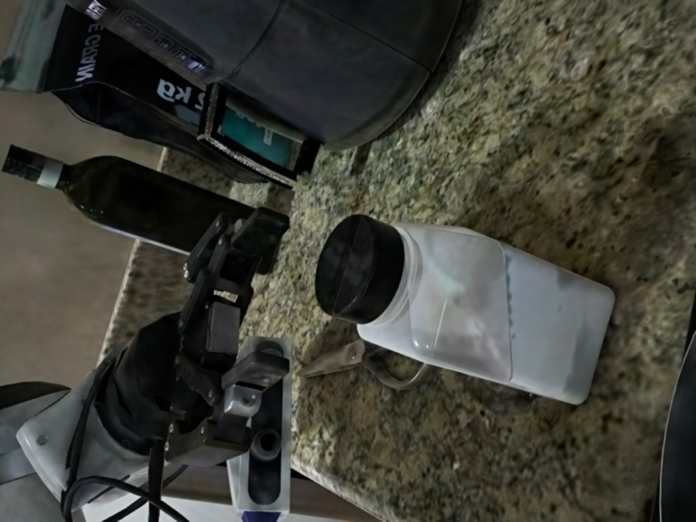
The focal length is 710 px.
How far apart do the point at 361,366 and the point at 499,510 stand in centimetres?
20.9

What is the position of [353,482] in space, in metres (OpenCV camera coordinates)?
(0.005, 0.185, 0.592)

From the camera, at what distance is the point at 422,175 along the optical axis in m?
0.642

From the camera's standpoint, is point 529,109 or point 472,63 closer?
point 529,109

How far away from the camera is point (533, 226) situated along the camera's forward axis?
0.504 m

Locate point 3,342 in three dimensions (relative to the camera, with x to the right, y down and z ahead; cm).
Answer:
(-44.7, 10.6, 92.0)

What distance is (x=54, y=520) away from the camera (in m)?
0.472

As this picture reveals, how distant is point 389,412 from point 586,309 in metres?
0.220

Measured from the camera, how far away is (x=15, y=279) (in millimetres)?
927

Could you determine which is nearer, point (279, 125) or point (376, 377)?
point (376, 377)

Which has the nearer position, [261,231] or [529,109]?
[261,231]

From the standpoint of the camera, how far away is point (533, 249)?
19.57 inches

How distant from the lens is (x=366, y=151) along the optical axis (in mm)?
742

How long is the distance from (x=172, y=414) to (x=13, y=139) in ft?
2.096

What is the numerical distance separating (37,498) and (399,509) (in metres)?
0.255

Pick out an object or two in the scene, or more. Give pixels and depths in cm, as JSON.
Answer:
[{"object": "white bottle", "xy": [430, 274], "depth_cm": 36.4}, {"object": "dark glass oil bottle", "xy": [107, 200], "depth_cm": 74.9}]

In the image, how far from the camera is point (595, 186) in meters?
0.467

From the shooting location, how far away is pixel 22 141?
928 millimetres
